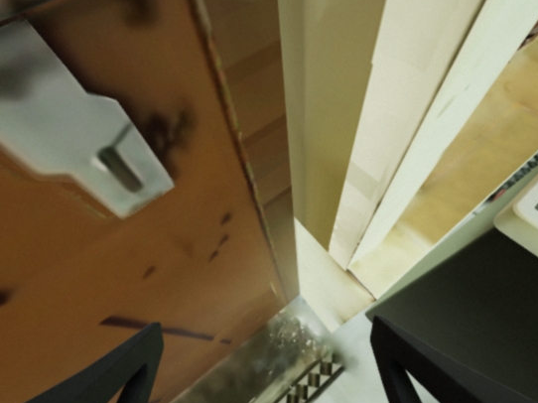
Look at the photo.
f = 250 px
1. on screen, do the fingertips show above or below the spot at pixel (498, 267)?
below
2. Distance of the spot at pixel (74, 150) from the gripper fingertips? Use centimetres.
13.8 cm
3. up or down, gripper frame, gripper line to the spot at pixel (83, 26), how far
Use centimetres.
12.7 cm up
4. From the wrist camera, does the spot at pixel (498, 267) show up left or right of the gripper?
right
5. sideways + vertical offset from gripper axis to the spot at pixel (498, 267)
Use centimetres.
30.2 cm right, 9.7 cm down
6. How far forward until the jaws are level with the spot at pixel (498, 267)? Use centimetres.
19.4 cm
